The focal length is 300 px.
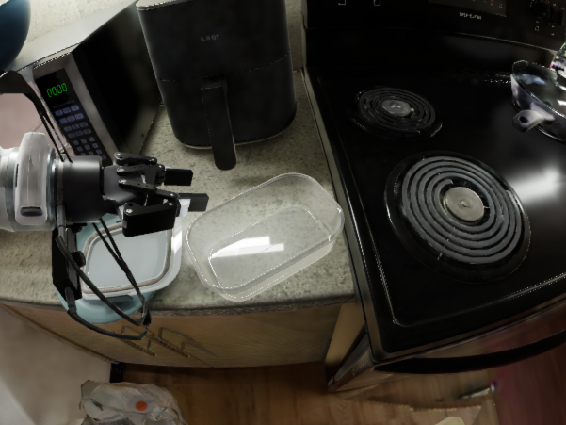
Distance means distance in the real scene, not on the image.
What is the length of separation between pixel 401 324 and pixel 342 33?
0.558 m

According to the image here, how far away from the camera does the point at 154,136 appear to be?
62.4cm

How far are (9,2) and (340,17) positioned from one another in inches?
25.36

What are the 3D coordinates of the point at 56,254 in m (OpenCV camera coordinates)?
(-0.242, 0.048, 0.259)

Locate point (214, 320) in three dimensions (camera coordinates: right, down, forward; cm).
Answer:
(-12.8, 20.2, 53.0)

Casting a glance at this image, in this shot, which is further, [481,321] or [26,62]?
[26,62]

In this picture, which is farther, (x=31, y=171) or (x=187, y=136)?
(x=187, y=136)

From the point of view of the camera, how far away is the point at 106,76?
41.9cm

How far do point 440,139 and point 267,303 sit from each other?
392 mm

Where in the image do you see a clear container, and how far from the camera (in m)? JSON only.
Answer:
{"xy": [296, 212], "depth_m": 0.463}

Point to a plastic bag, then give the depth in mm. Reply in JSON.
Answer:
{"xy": [118, 418], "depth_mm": 692}

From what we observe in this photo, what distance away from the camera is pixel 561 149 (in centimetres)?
44.0

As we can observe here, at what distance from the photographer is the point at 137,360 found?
93.3 cm

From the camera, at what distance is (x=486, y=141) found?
0.460 m

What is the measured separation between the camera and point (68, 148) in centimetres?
56.4

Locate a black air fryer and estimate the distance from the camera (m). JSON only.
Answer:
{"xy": [224, 18], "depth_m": 0.369}

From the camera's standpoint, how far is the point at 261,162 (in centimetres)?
54.0

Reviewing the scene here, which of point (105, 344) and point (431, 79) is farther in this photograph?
point (105, 344)

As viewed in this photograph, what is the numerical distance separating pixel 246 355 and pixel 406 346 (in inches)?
25.81

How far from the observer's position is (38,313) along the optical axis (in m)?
0.546
